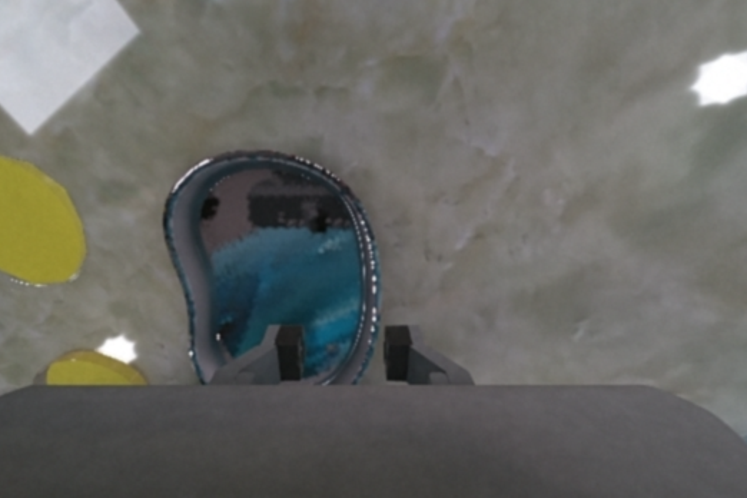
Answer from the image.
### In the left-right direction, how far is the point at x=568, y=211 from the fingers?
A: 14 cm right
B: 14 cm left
A

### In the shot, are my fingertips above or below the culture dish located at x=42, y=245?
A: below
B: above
A

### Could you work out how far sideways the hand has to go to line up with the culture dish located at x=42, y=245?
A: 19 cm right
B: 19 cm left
B

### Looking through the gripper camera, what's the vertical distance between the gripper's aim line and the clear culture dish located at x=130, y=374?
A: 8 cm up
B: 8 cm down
B

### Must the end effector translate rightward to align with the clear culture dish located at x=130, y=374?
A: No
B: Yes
A

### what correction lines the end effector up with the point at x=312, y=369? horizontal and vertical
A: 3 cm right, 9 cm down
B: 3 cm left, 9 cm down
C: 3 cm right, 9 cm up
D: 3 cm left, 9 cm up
B

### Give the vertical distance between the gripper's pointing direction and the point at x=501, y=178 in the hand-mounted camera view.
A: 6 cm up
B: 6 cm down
A

